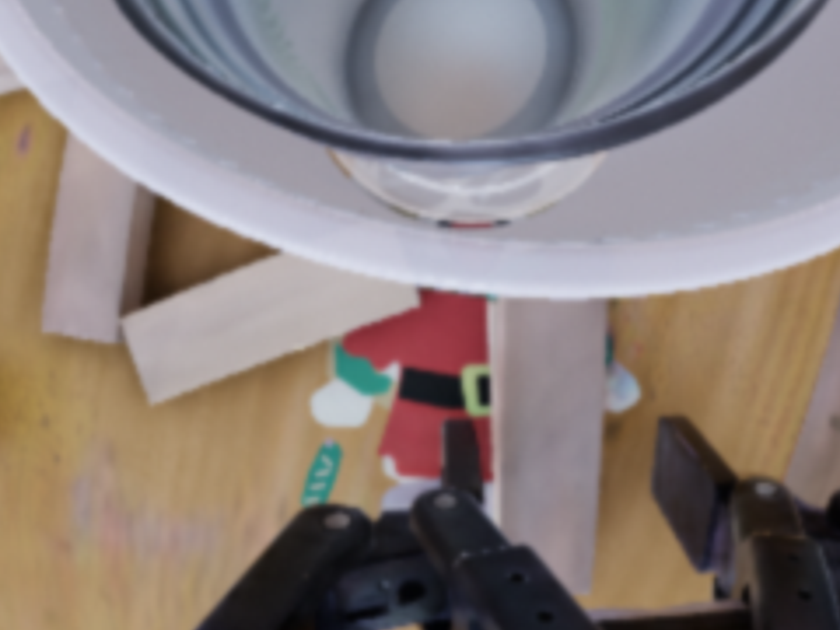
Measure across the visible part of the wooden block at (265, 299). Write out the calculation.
Real span ≈ 2.4 cm
Opposite edges: (252, 263), (286, 353)
Apparent span = √((286 - 252)² + (353 - 263)²) = 96 px
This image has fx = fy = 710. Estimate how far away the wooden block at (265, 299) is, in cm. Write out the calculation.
Depth = focal length · real span / apparent span = 710 · 2.4 / 96 = 17.8 cm
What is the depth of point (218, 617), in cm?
8.9
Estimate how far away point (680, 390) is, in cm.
19.2
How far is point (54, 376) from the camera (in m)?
0.188
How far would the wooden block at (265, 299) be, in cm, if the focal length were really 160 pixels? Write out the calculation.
Depth = focal length · real span / apparent span = 160 · 2.4 / 96 = 4.0 cm
